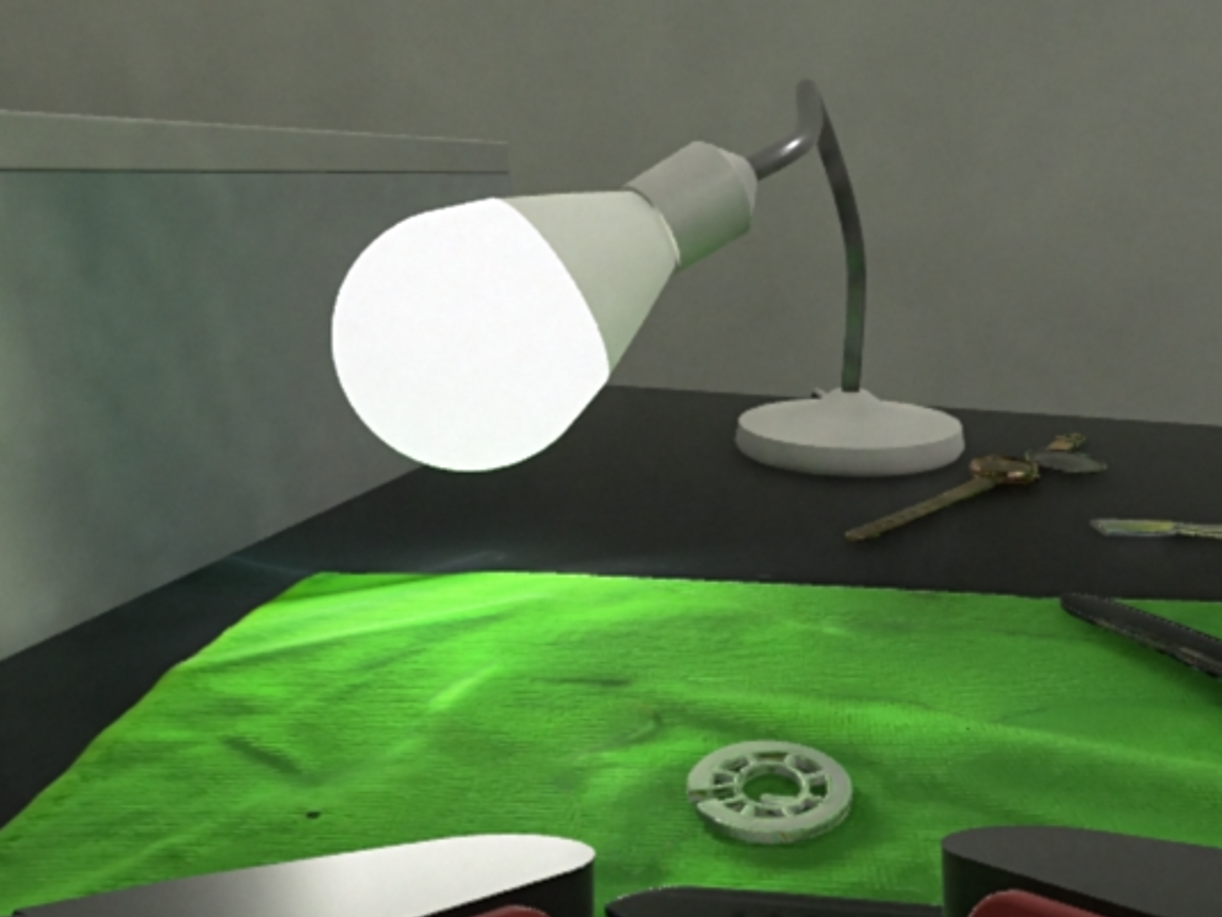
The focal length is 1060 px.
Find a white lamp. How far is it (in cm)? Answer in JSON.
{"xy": [457, 325], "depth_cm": 31.2}
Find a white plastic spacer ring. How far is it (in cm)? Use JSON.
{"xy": [767, 826], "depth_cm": 22.6}
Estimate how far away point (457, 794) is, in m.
0.244
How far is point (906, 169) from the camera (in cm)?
106.7
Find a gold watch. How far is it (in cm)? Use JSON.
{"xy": [1027, 471], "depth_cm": 48.9}
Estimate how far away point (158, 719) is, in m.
0.277
